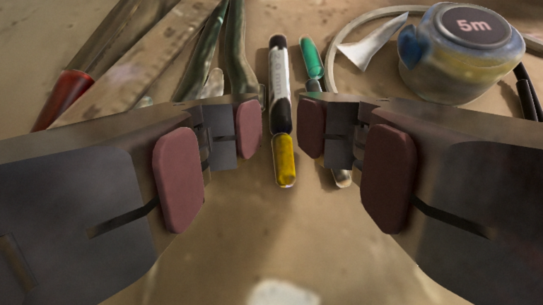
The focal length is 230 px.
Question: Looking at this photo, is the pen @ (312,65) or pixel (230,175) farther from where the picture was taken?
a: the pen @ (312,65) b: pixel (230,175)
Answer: a: the pen @ (312,65)

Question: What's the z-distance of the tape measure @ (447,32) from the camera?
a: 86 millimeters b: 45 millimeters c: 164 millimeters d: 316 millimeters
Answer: c: 164 millimeters

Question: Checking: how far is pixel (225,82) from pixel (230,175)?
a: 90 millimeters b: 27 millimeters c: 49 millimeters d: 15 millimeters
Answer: a: 90 millimeters

